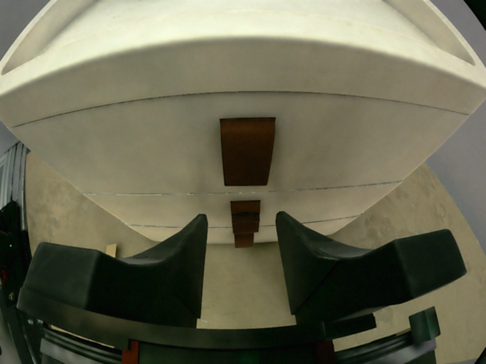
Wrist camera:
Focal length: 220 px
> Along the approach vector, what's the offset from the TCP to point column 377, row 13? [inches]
Estimated 2 in.
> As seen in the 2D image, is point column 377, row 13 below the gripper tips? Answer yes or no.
No.
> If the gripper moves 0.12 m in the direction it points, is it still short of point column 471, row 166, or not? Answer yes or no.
No
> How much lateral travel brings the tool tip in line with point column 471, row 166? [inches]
16 in to the right, roughly.
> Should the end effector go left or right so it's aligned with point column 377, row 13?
Going by the photo, right.
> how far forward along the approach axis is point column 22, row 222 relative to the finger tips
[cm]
5 cm from the fingertips.
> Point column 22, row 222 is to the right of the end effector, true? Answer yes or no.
No
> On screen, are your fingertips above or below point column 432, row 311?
In the photo, the fingertips are above point column 432, row 311.
